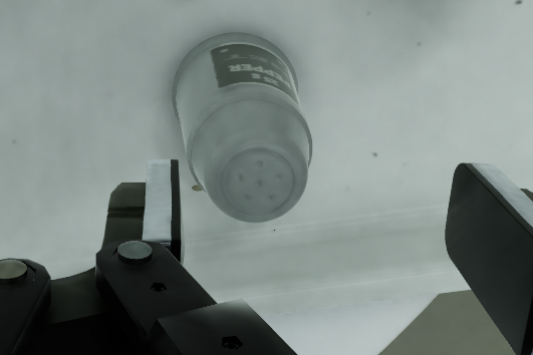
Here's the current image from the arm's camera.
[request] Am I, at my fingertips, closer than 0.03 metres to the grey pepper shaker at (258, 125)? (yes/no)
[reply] No.
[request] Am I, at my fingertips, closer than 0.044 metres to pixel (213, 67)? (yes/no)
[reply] No.
